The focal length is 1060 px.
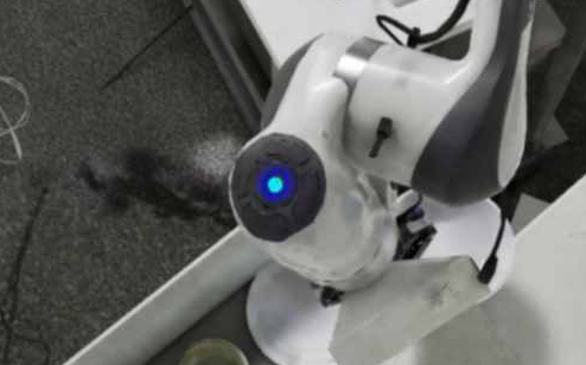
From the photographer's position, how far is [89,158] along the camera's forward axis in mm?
2150

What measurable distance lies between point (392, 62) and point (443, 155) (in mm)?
79

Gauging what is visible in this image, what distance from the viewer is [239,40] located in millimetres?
1893

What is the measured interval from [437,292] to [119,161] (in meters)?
1.409

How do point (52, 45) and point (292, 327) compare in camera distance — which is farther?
point (52, 45)

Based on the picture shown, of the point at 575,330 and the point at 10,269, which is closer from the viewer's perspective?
the point at 575,330

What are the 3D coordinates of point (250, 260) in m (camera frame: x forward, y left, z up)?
(1.257, 0.050, -0.092)

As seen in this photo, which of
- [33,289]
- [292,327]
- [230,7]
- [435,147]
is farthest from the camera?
[33,289]

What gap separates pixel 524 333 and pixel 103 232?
1.180 meters

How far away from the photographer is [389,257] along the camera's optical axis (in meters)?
0.833

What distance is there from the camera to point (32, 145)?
7.096 feet

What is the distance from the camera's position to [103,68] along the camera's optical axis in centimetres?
223.4

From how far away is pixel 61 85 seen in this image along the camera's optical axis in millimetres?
2218

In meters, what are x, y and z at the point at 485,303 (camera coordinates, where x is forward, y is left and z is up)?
(1.088, -0.200, -0.126)

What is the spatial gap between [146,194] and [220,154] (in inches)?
6.65

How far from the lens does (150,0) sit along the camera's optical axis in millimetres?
2301

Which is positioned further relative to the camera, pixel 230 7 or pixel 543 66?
pixel 543 66

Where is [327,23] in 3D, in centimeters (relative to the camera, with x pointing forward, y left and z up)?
(139.8, -4.6, 21.2)

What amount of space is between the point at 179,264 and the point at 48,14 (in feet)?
2.128

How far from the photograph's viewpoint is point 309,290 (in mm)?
1297

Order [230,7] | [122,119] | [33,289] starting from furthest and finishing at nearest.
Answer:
[122,119] → [33,289] → [230,7]

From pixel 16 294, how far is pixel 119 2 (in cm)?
67.6

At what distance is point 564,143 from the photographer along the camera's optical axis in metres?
2.152
